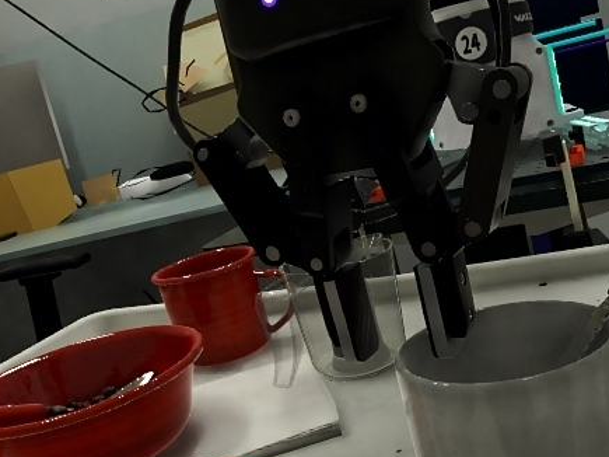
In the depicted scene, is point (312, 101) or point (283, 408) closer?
point (312, 101)

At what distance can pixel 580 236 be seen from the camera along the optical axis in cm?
68.7

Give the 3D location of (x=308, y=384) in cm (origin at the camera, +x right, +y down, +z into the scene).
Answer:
(0.3, 10.7, 53.7)

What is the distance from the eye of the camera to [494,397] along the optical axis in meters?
0.249

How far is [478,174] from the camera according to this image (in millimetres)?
265

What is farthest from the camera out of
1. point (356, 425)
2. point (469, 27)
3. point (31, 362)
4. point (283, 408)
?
point (469, 27)

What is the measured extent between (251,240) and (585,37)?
109.5cm

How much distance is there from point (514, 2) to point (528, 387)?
685 millimetres

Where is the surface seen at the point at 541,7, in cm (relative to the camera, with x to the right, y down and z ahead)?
(38.8, -36.1, 129.9)

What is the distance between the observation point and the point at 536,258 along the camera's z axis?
2.115ft

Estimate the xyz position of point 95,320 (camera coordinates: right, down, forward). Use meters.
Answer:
(-0.219, 0.097, 0.822)

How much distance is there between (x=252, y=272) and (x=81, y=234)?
1292 mm

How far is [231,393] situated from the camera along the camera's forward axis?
56.0 cm

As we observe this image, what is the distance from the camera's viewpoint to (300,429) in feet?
1.522

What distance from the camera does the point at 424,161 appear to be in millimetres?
297

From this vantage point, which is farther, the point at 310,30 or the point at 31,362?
the point at 31,362

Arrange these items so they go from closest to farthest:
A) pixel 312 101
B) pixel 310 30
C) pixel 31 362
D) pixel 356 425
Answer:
pixel 310 30
pixel 312 101
pixel 356 425
pixel 31 362

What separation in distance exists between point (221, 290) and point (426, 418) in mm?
376

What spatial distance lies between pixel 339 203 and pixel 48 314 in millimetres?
1726

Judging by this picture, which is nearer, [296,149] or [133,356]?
[296,149]

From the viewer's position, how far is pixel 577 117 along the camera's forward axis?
870 mm

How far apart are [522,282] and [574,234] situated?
0.254 ft

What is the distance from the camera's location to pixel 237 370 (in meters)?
0.619
